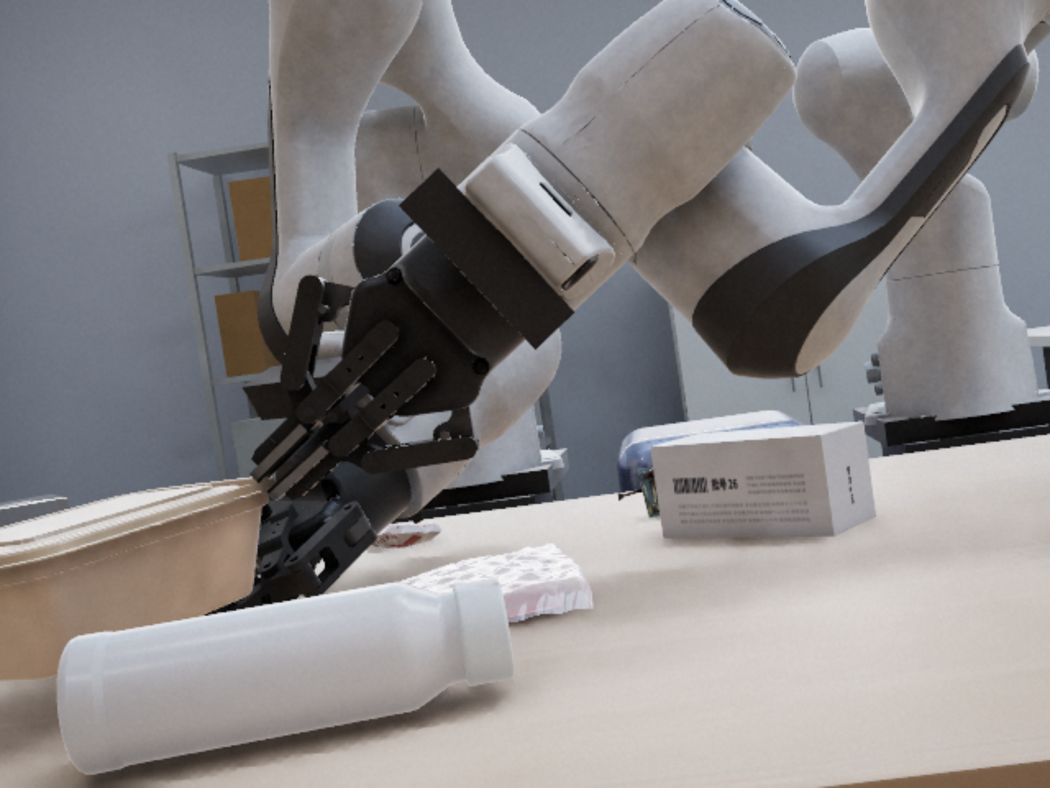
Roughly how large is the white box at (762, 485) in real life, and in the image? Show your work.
Real span ≈ 14.1 cm
Edge pixels: (656, 493), (871, 477)
Span in pixels = √((871 − 656)² + (493 − 477)²) = 216 px
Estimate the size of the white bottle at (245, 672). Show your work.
Real span ≈ 14.8 cm
Edge pixels: (57, 710), (459, 631)
Span in pixels = √((459 − 57)² + (710 − 631)²) = 410 px
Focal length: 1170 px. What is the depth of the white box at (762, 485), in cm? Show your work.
Distance from the camera = focal length × real span ÷ span in pixels = 1170 × 14.1 ÷ 216 = 76.4 cm
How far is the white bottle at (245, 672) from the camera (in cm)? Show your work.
Distance from the camera = focal length × real span ÷ span in pixels = 1170 × 14.8 ÷ 410 = 42.2 cm
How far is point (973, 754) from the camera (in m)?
0.346
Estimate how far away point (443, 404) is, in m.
0.602
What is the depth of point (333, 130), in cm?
86.9
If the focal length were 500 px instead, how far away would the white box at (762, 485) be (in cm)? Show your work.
Distance from the camera = focal length × real span ÷ span in pixels = 500 × 14.1 ÷ 216 = 32.6 cm
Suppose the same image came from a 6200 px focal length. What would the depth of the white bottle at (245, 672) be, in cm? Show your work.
Distance from the camera = focal length × real span ÷ span in pixels = 6200 × 14.8 ÷ 410 = 223.8 cm
